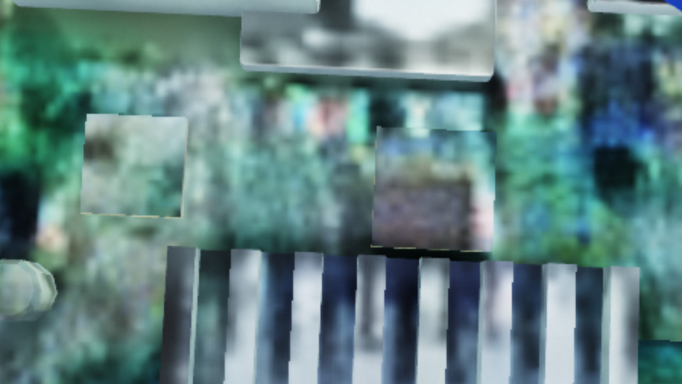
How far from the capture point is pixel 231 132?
12.0 cm

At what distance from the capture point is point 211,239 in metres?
0.12

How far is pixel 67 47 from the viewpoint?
121 millimetres

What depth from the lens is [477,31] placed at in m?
0.12

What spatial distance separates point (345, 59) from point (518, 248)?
0.03 meters

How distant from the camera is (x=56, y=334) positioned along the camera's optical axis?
0.12m

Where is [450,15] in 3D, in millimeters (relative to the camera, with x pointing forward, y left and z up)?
(119, -11, 18)

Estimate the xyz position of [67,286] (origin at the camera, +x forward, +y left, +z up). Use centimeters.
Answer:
(11.9, 2.7, -0.9)

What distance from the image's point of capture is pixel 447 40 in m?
0.12

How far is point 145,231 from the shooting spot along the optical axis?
11.9cm

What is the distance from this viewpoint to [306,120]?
0.12 metres

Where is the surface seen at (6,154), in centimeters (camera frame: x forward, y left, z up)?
(12.0, 3.4, 0.4)

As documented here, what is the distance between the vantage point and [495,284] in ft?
0.36
